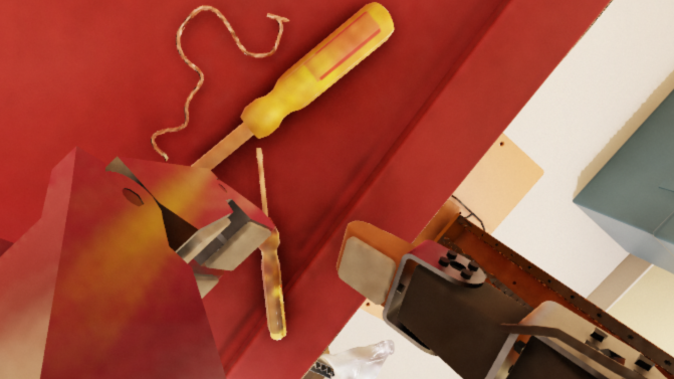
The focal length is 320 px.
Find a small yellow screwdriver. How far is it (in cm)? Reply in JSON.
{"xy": [273, 312], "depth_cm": 19.7}
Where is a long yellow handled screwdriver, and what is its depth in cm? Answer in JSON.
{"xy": [366, 35], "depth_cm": 15.4}
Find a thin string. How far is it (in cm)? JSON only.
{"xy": [220, 16], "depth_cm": 15.8}
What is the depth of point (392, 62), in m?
0.181
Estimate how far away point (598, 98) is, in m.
1.160
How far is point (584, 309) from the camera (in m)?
0.482
